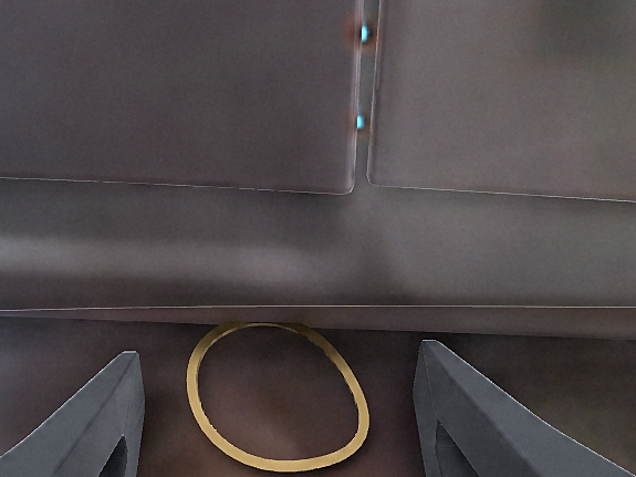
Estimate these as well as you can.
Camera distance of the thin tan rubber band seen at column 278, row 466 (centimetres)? Roughly 10.9 centimetres from the viewpoint.
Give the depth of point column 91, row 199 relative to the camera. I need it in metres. Depth: 0.094 metres.
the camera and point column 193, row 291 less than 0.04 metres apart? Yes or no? no
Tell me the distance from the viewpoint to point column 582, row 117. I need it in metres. About 0.083 metres from the camera.
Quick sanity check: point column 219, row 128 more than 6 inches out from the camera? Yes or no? no
